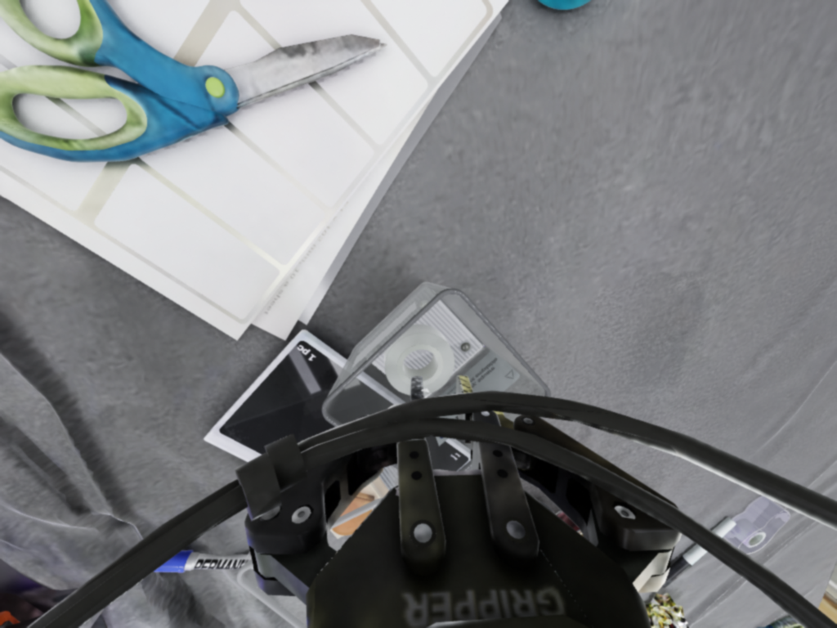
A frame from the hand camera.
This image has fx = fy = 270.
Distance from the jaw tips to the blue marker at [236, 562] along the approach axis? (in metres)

0.031 metres

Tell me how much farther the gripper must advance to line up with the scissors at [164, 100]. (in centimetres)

0.9 centimetres

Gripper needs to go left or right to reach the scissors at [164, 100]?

Left

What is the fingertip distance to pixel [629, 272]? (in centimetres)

19.9 centimetres

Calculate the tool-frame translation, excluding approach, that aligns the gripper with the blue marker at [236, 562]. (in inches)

Left 7.3 inches and down 7.9 inches

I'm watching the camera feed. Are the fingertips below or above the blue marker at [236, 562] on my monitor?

Above

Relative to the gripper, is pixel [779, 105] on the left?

No

